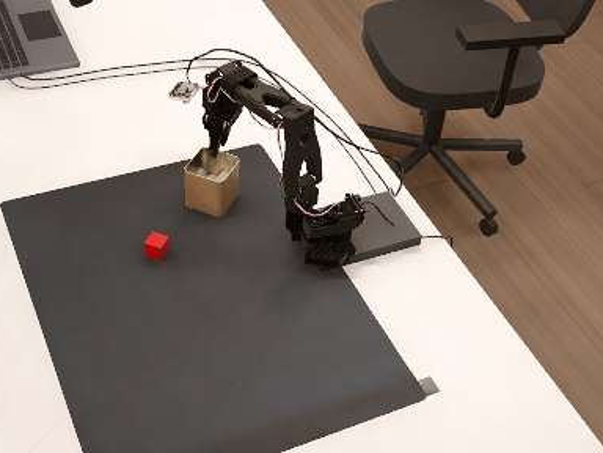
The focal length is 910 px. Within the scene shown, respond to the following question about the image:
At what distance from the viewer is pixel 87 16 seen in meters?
2.03

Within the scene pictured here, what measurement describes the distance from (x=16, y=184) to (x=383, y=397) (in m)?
0.75

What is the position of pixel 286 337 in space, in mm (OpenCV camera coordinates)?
(-23, 171, 1410)

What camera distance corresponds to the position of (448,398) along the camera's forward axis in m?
1.35

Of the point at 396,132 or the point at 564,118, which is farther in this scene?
the point at 564,118

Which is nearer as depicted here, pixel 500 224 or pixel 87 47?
pixel 87 47

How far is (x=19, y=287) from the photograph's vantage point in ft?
4.75

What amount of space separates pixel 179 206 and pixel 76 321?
0.30m

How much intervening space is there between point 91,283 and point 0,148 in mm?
389

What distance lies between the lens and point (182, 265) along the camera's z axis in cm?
150.4

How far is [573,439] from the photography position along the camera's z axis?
4.311ft

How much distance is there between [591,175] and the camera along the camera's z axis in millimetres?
2937

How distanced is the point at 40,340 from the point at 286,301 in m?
0.38

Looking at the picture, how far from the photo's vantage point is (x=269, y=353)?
4.545 feet

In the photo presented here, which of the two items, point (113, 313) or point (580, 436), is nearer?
point (580, 436)

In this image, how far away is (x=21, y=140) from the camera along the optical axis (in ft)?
5.59

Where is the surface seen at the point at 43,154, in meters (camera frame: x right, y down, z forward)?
(-0.472, -0.131, 1.680)
